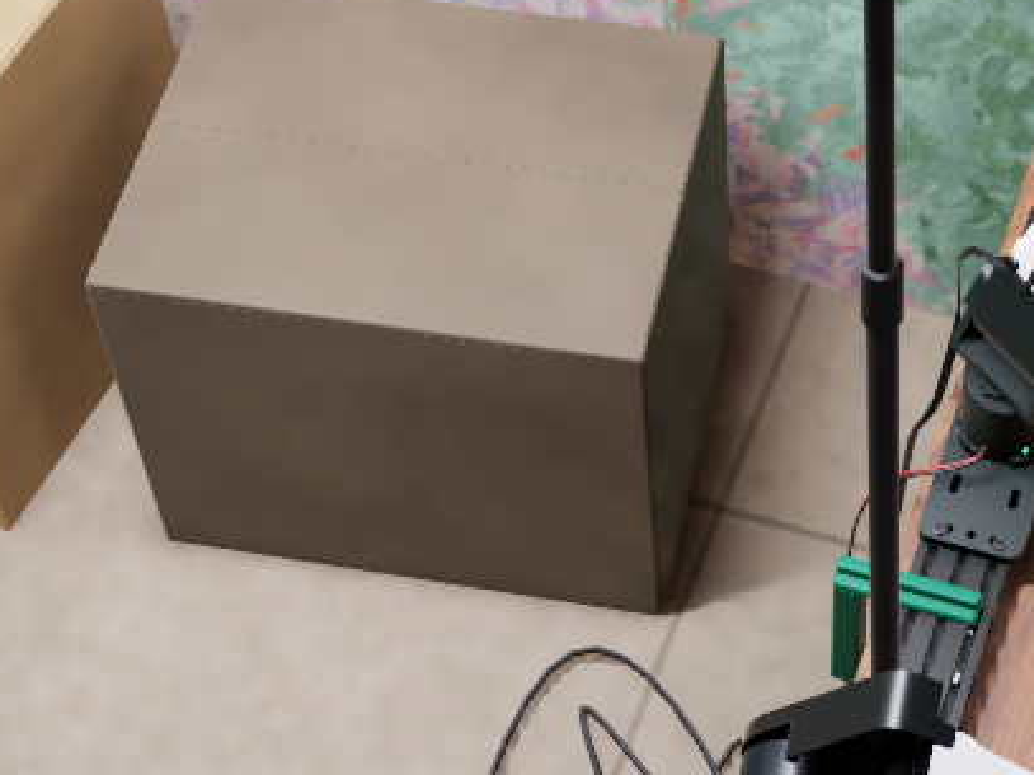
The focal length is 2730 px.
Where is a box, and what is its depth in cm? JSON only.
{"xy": [415, 346], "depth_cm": 235.6}
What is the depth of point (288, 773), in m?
2.536
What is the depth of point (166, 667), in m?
2.613
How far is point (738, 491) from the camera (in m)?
2.718
